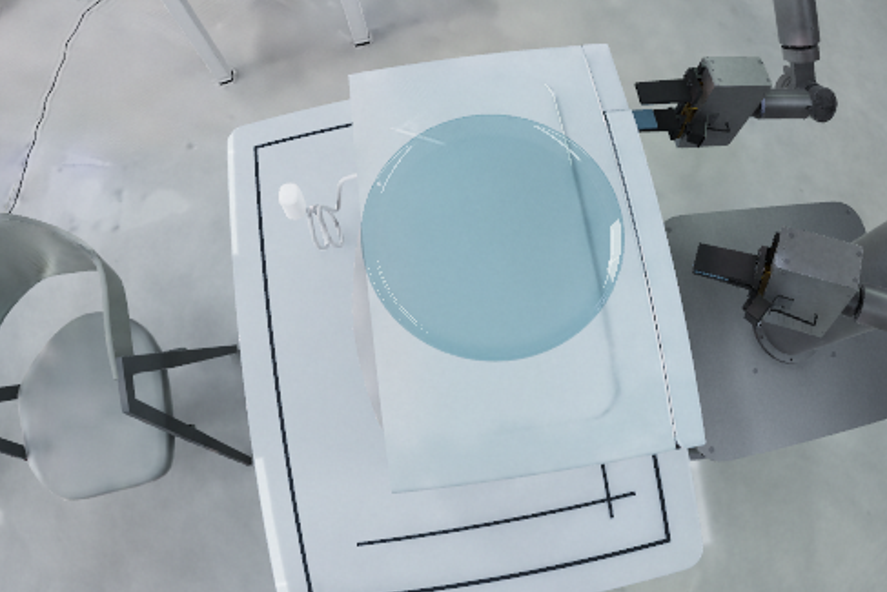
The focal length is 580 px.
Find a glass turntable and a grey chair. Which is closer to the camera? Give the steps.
Glass turntable: at (514, 266), depth ≈ 52.6 cm
Grey chair: at (95, 439), depth ≈ 115.2 cm
Depths: 52.6 < 115.2
Closer: glass turntable
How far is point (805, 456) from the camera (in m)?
1.428
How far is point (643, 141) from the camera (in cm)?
166.6
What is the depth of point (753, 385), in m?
1.087
